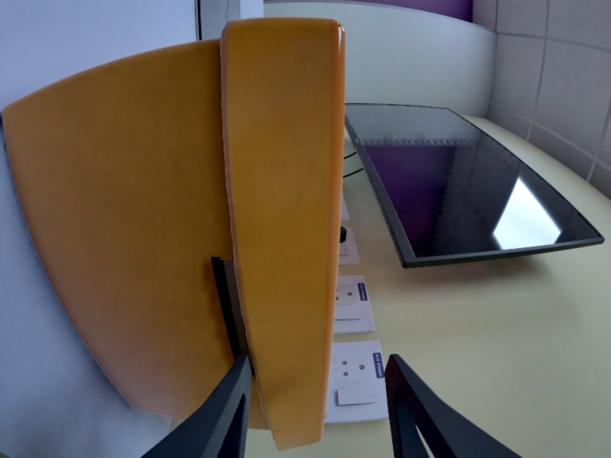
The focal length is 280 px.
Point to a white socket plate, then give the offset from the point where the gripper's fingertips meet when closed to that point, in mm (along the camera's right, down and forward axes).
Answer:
[365, 393], offset (67, 145, 191)

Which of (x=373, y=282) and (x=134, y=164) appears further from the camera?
(x=373, y=282)

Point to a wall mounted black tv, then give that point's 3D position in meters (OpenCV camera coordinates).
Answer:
[430,178], at (0.268, -0.109, 0.558)

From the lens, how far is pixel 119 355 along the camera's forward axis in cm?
13.9

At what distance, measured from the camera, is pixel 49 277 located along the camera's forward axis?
0.374 ft

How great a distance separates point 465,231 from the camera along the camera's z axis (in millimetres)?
417

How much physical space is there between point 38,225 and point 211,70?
122 millimetres

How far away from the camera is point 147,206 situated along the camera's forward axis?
0.094m

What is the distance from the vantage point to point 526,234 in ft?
1.315

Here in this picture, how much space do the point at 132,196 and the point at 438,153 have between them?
28.94 inches

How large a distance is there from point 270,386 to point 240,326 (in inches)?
7.03

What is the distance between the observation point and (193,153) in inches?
3.38

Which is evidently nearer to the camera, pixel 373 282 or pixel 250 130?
pixel 250 130

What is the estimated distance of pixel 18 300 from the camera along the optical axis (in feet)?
0.299

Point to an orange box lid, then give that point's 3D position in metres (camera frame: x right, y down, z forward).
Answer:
[270,231], at (-0.011, 0.001, 0.085)

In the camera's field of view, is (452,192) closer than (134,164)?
No

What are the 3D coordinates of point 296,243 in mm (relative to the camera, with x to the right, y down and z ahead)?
(-3, 5, 89)

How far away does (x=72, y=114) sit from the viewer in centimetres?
7.7

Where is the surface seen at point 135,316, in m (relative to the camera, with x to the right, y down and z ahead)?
(-0.086, 0.044, 0.120)

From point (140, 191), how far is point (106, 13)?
187mm
